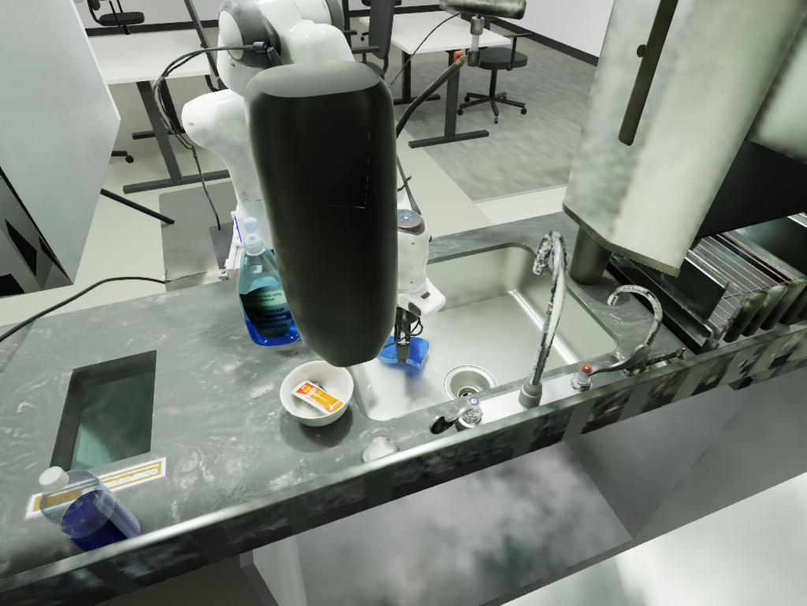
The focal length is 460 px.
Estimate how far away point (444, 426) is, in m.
0.677
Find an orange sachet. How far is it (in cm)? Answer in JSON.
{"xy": [308, 390], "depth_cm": 77.9}
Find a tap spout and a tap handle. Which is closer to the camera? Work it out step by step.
Tap spout: pixel (551, 319), depth: about 63.2 cm
Tap handle: pixel (638, 355), depth: about 75.5 cm
Comparison: 63.2 < 75.5
Answer: tap spout
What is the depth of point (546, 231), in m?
1.196
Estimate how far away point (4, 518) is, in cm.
64.8
